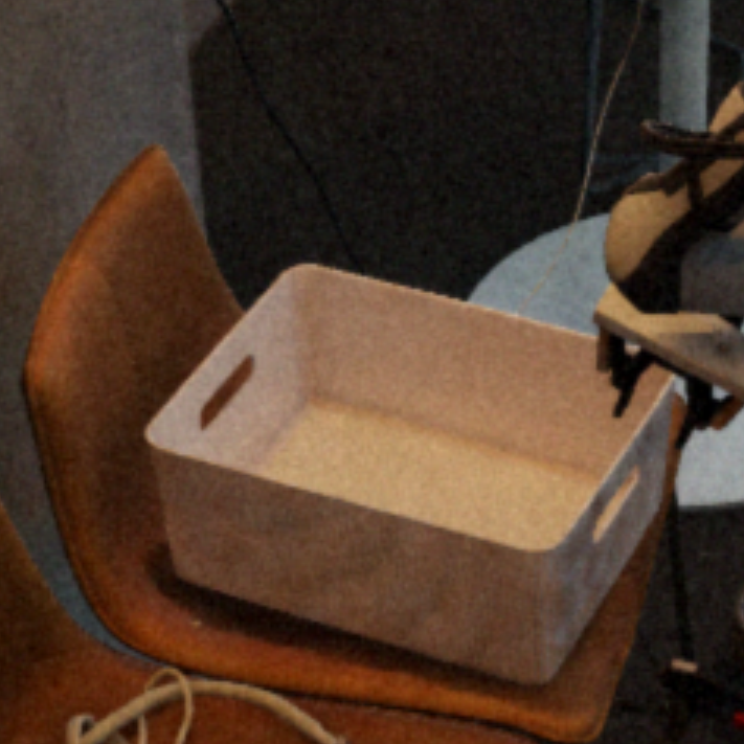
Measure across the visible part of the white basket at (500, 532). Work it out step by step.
Actual size ≈ 42.1 cm
Opposite edges: (175, 395), (643, 535)
Apparent size = √((643 − 175)² + (535 − 395)²) = 488 px
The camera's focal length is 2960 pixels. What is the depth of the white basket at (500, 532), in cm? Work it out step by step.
Depth = focal length × actual size / apparent size = 2960 × 42.1 / 488 = 255.4 cm
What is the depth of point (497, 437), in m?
2.695
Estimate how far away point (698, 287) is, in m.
2.109
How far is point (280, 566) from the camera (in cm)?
250.6
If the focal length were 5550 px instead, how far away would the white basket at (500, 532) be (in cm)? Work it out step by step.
Depth = focal length × actual size / apparent size = 5550 × 42.1 / 488 = 478.8 cm
